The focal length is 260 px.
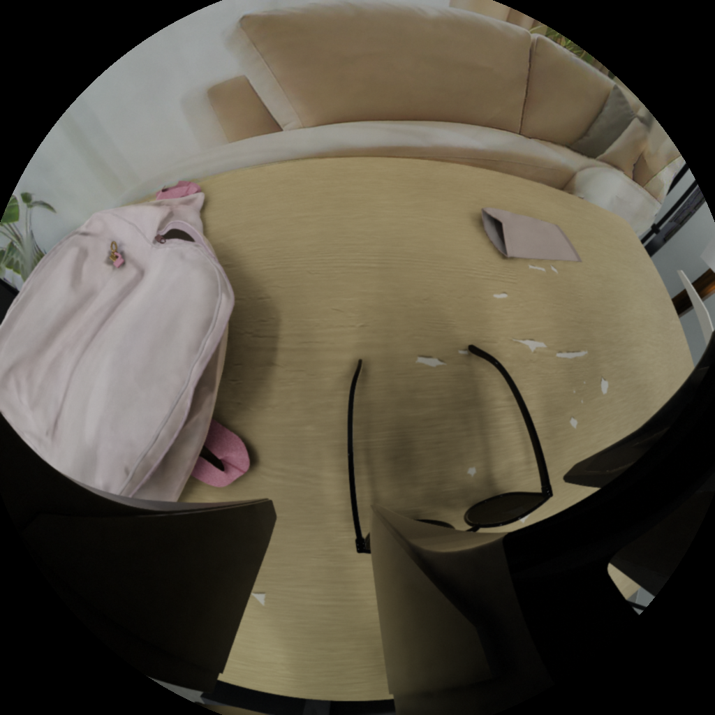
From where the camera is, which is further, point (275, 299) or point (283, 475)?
point (275, 299)

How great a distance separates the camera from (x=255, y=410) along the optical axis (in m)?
0.216

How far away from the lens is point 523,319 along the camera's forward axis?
0.248m

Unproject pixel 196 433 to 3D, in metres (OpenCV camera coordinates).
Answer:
(-0.119, 0.056, 0.164)

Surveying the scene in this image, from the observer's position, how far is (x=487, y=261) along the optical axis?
0.901ft

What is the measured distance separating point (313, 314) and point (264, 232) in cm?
14.3

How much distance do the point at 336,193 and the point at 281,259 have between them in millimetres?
137

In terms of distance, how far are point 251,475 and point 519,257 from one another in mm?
386

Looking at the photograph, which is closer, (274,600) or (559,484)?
(274,600)

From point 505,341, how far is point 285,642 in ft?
1.215

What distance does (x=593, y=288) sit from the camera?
26.9cm

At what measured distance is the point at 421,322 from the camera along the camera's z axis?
0.804 feet

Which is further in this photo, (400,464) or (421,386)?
(421,386)

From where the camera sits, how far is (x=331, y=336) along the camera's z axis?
24.0 cm

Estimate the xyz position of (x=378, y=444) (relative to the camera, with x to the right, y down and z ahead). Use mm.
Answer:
(17, 71, 206)

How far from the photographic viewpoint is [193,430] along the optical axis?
0.160 m

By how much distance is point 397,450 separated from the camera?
0.204 meters

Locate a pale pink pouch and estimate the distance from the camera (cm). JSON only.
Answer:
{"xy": [542, 234], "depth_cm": 28.7}

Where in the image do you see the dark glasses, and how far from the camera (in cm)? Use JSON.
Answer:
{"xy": [499, 516], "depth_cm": 14.8}
